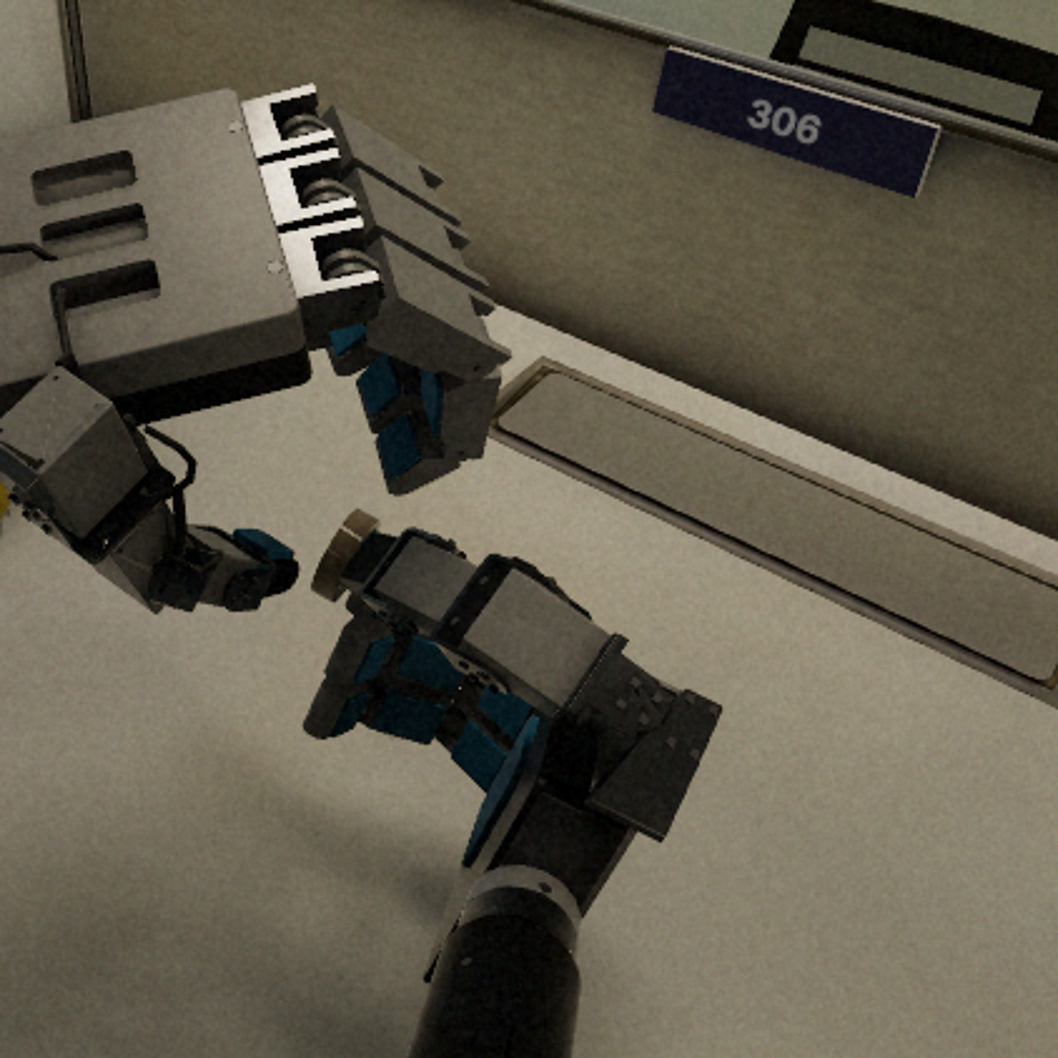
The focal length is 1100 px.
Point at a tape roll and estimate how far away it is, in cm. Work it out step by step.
Pixel: (342, 545)
Edges: (321, 596), (365, 514)
Size in pixels = √((365 − 321)² + (596 − 514)²) = 93 px
Real size ≈ 3.9 cm
Distance from the camera = focal length × real size / size in pixels = 1100 × 3.9 / 93 = 46.1 cm
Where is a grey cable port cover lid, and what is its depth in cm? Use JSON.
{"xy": [963, 607], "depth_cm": 79.8}
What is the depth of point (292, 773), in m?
0.657
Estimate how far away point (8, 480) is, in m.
0.307
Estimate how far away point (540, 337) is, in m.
1.029
